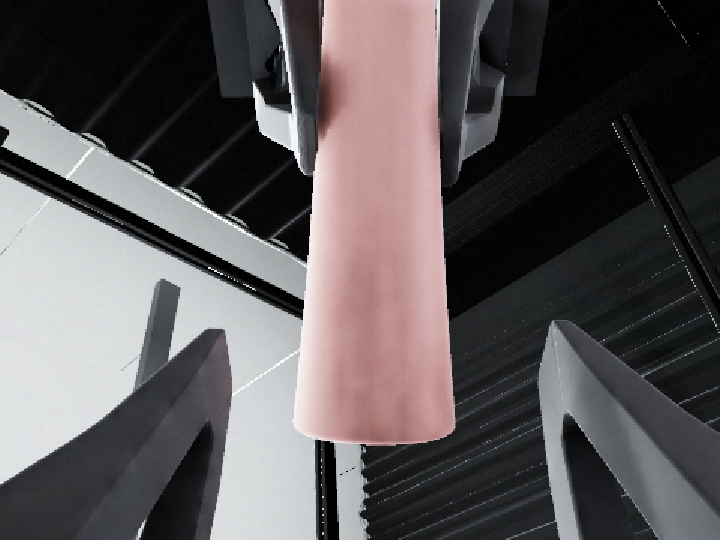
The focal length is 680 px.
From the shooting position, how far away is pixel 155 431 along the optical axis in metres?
0.078

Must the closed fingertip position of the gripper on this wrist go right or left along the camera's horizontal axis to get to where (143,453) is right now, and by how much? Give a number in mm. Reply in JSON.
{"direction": "left", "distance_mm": 28}

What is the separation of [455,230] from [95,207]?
885mm

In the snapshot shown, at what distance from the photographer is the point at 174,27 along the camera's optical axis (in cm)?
161.2

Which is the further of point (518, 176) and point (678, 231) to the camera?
point (518, 176)

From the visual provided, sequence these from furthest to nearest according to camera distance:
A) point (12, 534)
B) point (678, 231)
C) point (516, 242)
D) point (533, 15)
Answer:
1. point (516, 242)
2. point (678, 231)
3. point (533, 15)
4. point (12, 534)

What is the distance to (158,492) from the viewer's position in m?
0.080

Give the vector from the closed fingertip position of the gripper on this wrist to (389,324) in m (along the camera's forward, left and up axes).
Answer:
(0.005, -0.001, 0.004)

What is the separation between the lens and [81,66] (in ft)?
5.577

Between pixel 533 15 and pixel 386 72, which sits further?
pixel 533 15

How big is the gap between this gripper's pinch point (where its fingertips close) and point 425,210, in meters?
0.027

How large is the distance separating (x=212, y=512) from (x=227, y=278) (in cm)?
178.5

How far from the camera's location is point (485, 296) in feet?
6.449

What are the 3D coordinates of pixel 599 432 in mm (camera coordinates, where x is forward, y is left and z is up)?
(86, -30, -21)

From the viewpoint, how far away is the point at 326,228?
0.123 m

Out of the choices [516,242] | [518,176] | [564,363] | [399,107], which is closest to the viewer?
[564,363]

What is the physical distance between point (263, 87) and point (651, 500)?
0.485ft

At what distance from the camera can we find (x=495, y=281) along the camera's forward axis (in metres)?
1.956

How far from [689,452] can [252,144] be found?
192.0 cm

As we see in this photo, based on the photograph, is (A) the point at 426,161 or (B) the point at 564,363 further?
(A) the point at 426,161

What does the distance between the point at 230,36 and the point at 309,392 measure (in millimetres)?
133

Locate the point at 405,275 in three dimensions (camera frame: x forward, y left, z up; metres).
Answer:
(0.120, -0.008, -0.001)

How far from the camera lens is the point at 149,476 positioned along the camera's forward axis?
0.253 ft

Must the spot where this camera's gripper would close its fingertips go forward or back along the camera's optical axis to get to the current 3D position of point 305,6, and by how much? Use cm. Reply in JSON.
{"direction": "forward", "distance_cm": 2.1}

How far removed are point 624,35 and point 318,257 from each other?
1813 mm

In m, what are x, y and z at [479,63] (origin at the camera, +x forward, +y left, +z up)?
(0.188, -0.033, 0.057)

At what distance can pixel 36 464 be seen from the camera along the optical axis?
7.0 centimetres
